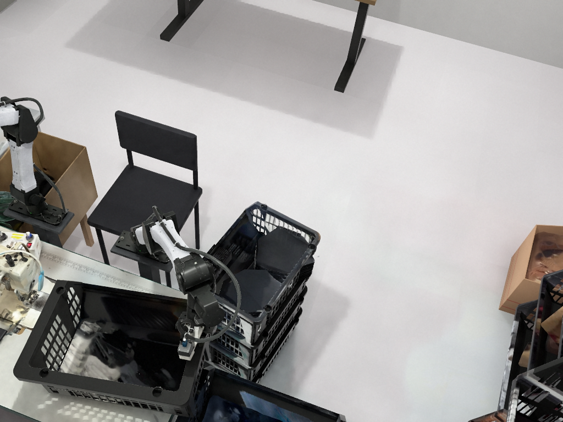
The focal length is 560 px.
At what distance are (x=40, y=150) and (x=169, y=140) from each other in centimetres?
67.4

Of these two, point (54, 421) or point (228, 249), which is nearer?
point (54, 421)

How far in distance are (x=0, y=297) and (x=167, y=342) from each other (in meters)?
0.574

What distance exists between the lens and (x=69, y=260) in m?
1.887

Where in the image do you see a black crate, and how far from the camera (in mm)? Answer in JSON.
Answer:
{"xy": [103, 343], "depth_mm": 1676}

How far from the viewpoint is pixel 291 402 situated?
5.716 ft

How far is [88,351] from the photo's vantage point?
165.9 centimetres

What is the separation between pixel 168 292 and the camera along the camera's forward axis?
1.848 metres

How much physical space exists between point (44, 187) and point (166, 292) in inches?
40.63

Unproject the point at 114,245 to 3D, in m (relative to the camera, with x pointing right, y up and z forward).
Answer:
(-0.579, -0.119, 1.934)

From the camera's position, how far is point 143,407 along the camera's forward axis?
61.11 inches

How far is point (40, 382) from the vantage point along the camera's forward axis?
143.3 cm

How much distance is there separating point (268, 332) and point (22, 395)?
817 mm

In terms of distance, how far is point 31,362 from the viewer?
4.850 feet

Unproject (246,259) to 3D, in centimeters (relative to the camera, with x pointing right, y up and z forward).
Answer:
(-13.9, -18.9, 218.8)

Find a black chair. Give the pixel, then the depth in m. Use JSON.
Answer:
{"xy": [142, 138], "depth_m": 2.326}

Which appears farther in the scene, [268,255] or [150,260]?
[268,255]

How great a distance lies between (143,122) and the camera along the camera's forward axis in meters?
2.257

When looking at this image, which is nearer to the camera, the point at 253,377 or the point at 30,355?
the point at 30,355
